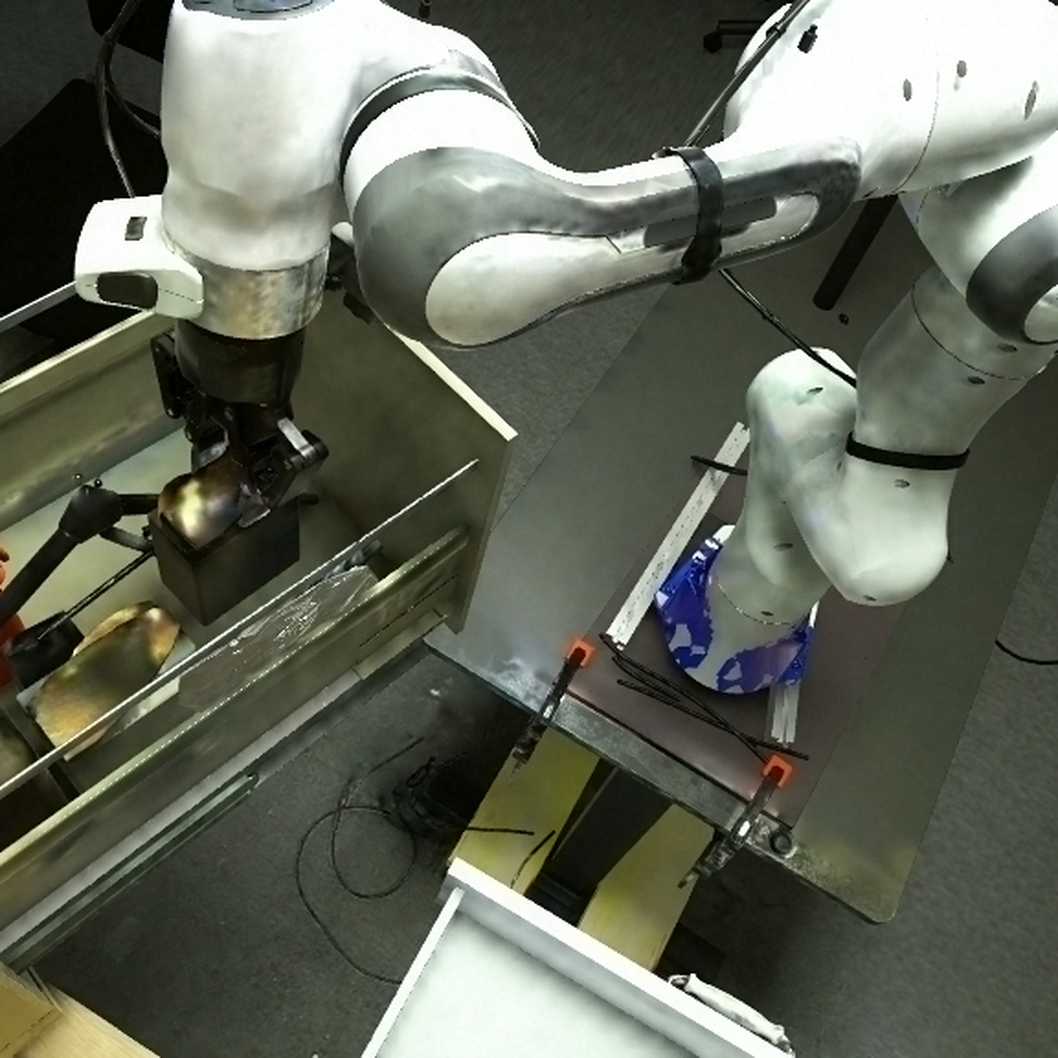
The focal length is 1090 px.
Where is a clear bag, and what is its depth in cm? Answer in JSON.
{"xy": [269, 636], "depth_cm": 73.1}
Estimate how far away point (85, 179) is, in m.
2.019
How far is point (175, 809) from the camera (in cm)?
82.2
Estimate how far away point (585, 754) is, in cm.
190.3
